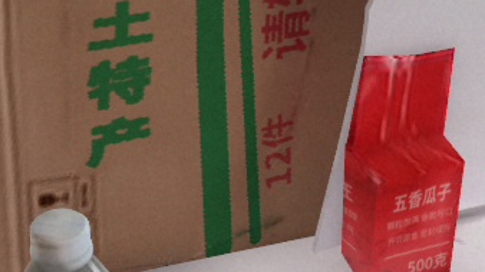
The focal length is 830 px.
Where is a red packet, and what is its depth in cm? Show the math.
Pixel: (426, 178)
Edge pixels: (344, 170), (463, 174)
Apparent size = √((463 - 344)² + (174 - 170)²) = 119 px
Real size ≈ 8.9 cm
Distance from the camera = focal length · real size / apparent size = 830 · 8.9 / 119 = 62.1 cm
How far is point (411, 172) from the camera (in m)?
0.62
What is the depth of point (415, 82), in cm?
63.4
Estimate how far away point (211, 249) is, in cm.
72.1
